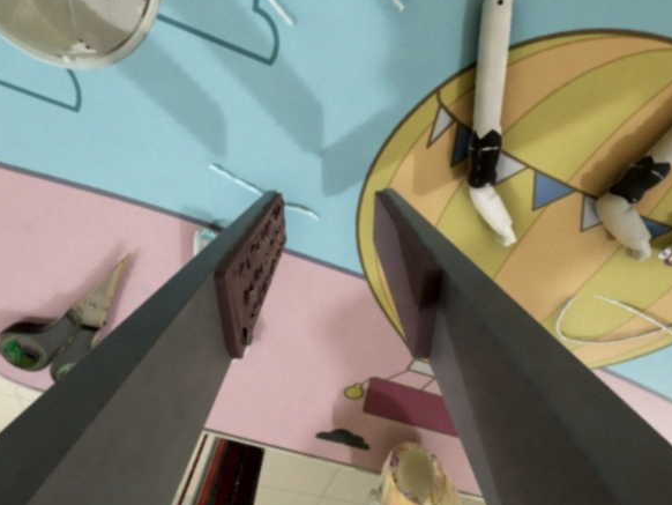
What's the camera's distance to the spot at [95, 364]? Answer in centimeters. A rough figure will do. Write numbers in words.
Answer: three centimetres
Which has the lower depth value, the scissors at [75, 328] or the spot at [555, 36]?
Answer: the spot at [555, 36]
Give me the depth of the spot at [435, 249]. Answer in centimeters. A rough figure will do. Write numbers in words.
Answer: five centimetres
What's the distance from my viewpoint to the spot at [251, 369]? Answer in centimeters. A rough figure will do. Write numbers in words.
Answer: eighteen centimetres
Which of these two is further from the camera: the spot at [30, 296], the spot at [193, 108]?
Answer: the spot at [30, 296]
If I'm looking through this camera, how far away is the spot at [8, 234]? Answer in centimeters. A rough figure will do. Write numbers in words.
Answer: thirteen centimetres
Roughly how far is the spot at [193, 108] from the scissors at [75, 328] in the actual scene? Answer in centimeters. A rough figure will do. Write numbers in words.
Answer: fourteen centimetres
